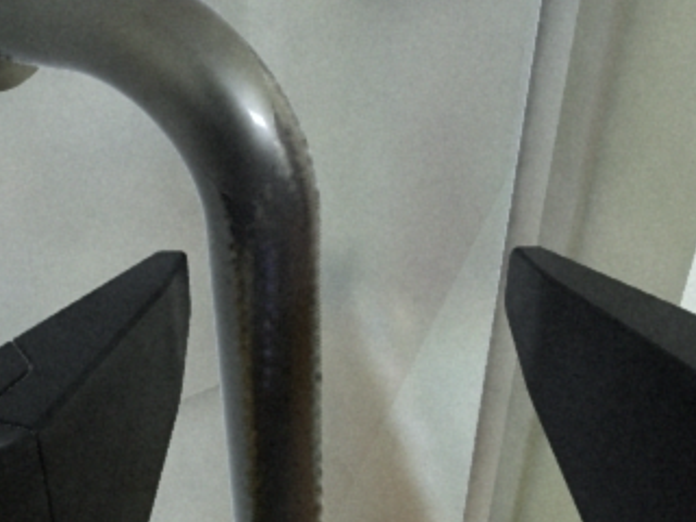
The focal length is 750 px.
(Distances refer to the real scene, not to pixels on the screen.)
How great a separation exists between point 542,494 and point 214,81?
1.006m

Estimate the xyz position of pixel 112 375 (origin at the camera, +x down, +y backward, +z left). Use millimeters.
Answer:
(11, -73, 23)

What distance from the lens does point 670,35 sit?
660 millimetres

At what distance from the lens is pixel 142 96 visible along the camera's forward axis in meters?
0.106

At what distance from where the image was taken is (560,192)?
0.822m

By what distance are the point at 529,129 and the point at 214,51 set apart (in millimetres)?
771

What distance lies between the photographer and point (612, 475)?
0.277 ft

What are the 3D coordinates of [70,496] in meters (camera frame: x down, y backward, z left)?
(0.020, -0.065, 0.024)

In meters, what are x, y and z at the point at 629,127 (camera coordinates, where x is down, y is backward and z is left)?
(-0.131, -0.725, -0.269)

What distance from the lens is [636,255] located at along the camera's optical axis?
767 millimetres

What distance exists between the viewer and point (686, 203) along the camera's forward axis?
27.60 inches

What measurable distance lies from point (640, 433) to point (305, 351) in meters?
0.062

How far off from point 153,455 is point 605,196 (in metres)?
0.748

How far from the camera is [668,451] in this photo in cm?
7.4

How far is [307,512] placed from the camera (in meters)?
0.151

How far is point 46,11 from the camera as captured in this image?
104 millimetres
